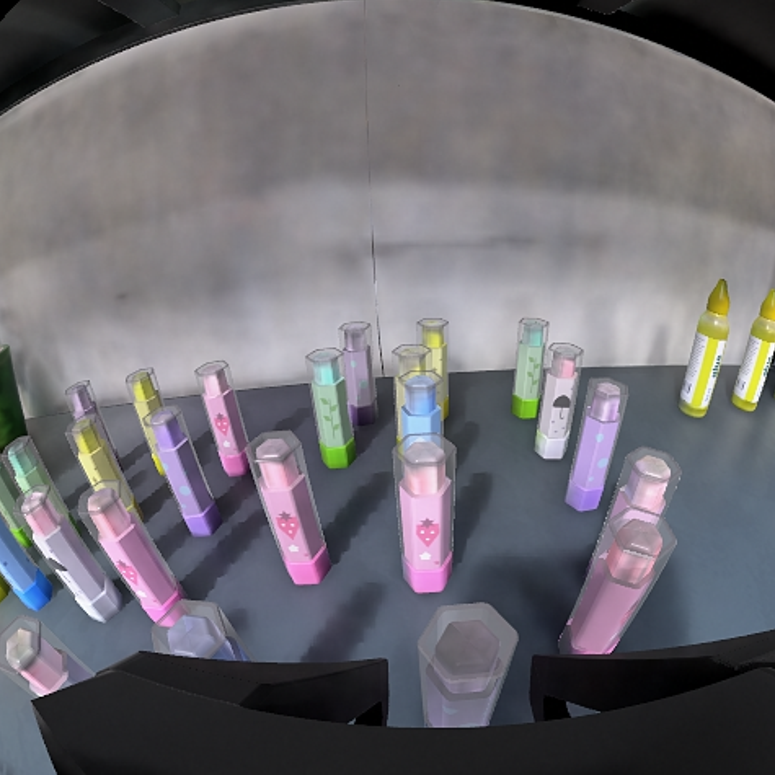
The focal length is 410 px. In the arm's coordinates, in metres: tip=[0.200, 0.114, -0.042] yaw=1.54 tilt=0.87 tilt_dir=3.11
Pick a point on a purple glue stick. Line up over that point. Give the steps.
Purple glue stick: at (609, 395)
Spot straight below the gripper: (452, 731)
Offset right in the image ≈ 0.077 m
Offset up in the image ≈ 0.119 m
Image right, in the arm's axes = (cos(yaw), sin(yaw)) = (cos(1.54), sin(1.54)) = (0.031, 1.000)
Image up, in the arm's axes = (-sin(yaw), cos(yaw)) = (-1.000, 0.031)
Move = offset right * image right + offset up * image up = 0.077 * (0.031, 1.000) + 0.119 * (-1.000, 0.031) = (-0.117, 0.081) m
New position = tip + move = (0.200, 0.114) + (-0.117, 0.081) = (0.083, 0.195) m
Distance to move = sqrt((-0.117)^2 + 0.081^2) = 0.142 m
Lined up already (within 0.02 m)? 0.142 >= 0.02, so no
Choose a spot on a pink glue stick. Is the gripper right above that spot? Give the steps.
Pink glue stick: at (286, 467)
Spot straight below the gripper: (452, 731)
Offset right in the image ≈ -0.062 m
Offset up in the image ≈ 0.071 m
Image right, in the arm's axes = (cos(yaw), sin(yaw)) = (cos(1.54), sin(1.54)) = (0.031, 1.000)
Image up, in the arm's axes = (-sin(yaw), cos(yaw)) = (-1.000, 0.031)
Move = offset right * image right + offset up * image up = -0.062 * (0.031, 1.000) + 0.071 * (-1.000, 0.031) = (-0.073, -0.060) m
New position = tip + move = (0.200, 0.114) + (-0.073, -0.060) = (0.127, 0.054) m
Distance to move = sqrt((-0.073)^2 + (-0.060)^2) = 0.094 m
Lined up (within 0.02 m)? 0.094 >= 0.02, so no
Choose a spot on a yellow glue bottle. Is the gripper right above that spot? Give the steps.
Yellow glue bottle: at (752, 353)
Spot straight below the gripper: (452, 731)
Offset right in the image ≈ 0.294 m
Offset up in the image ≈ 0.244 m
Image right, in the arm's axes = (cos(yaw), sin(yaw)) = (cos(1.54), sin(1.54)) = (0.031, 1.000)
Image up, in the arm's axes = (-sin(yaw), cos(yaw)) = (-1.000, 0.031)
Move = offset right * image right + offset up * image up = 0.294 * (0.031, 1.000) + 0.244 * (-1.000, 0.031) = (-0.235, 0.302) m
New position = tip + move = (0.200, 0.114) + (-0.235, 0.302) = (-0.035, 0.416) m
Distance to move = sqrt((-0.235)^2 + 0.302^2) = 0.383 m
Lined up (within 0.02 m)? 0.383 >= 0.02, so no
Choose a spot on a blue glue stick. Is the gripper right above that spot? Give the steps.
Blue glue stick: at (10, 560)
Spot straight below the gripper: (452, 731)
Offset right in the image ≈ -0.228 m
Offset up in the image ≈ 0.023 m
Image right, in the arm's axes = (cos(yaw), sin(yaw)) = (cos(1.54), sin(1.54)) = (0.031, 1.000)
Image up, in the arm's axes = (-sin(yaw), cos(yaw)) = (-1.000, 0.031)
Move = offset right * image right + offset up * image up = -0.228 * (0.031, 1.000) + 0.023 * (-1.000, 0.031) = (-0.030, -0.227) m
New position = tip + move = (0.200, 0.114) + (-0.030, -0.227) = (0.170, -0.113) m
Distance to move = sqrt((-0.030)^2 + (-0.227)^2) = 0.229 m
Lined up (within 0.02 m)? 0.229 >= 0.02, so no
